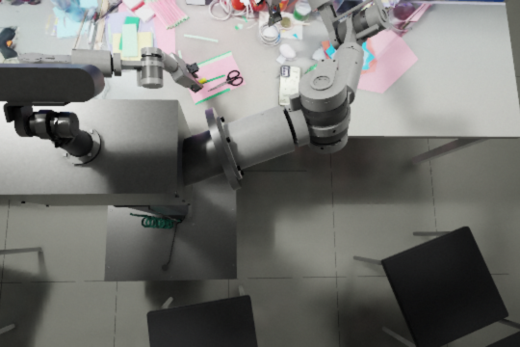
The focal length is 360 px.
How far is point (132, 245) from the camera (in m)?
1.574
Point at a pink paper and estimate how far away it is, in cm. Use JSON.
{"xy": [400, 57], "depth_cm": 144.0}
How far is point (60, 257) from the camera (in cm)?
195.3
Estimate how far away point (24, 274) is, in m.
1.929
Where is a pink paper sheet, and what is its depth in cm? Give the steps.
Position in the image: (223, 61)
Edges: (206, 60), (220, 94)
Apparent span = sqrt((220 - 206)**2 + (94 - 60)**2) = 37 px
Real span ~ 14.5 cm
Depth = focal length * real span / apparent span = 360 * 14.5 / 37 = 141.1 cm
